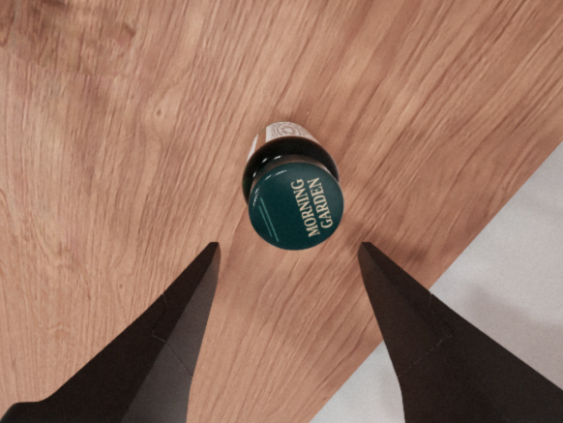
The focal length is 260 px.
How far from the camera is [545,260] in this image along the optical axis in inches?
7.57

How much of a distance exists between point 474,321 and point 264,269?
0.584ft

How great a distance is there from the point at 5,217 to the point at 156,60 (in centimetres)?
19.1

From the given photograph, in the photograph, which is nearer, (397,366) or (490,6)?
(397,366)

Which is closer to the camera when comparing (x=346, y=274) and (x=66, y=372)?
(x=346, y=274)

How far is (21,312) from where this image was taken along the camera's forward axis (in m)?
0.254

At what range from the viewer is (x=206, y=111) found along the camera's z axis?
18.2 centimetres

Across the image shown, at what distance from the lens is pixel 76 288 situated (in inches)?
9.65

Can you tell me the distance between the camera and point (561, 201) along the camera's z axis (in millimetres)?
196

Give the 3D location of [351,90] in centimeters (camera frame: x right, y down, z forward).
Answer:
(5.0, -8.8, 18.1)

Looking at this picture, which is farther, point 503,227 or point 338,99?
point 503,227

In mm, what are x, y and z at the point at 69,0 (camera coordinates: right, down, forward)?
(-135, -134, 148)

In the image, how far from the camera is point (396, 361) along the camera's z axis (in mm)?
102

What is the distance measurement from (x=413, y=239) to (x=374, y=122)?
0.114m

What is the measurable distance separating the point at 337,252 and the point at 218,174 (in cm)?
12.8

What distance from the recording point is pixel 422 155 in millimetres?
205

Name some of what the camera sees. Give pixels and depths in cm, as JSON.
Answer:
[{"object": "pill bottle", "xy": [300, 208], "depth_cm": 10.1}]

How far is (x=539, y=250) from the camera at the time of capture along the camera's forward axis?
0.198 meters
